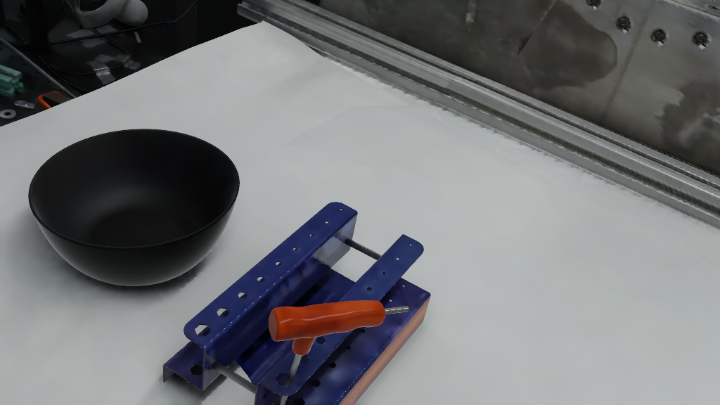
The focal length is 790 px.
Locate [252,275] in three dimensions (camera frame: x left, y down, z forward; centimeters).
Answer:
(8.0, 5.5, 58.8)

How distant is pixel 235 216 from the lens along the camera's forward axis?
75.6 cm

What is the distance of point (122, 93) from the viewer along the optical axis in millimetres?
856

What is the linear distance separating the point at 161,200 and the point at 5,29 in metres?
0.525

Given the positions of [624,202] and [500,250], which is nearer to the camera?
[500,250]

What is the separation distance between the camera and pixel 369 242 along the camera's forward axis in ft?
2.477

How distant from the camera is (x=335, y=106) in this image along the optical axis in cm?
92.8

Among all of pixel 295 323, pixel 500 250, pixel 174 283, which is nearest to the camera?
pixel 295 323

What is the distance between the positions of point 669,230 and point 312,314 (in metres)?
0.516

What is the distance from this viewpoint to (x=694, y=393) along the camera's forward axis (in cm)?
67.0

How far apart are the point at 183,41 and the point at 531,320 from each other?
1.114 m

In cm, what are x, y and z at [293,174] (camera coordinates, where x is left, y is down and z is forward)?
(6.9, -2.9, 81.8)

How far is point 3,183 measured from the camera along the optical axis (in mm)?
723

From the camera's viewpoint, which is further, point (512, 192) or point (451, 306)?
point (512, 192)

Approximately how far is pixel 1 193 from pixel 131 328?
8.14 inches

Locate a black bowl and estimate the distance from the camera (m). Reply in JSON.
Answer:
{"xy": [159, 214], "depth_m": 0.735}

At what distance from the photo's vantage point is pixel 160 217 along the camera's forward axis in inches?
28.83

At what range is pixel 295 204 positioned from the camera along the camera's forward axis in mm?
782
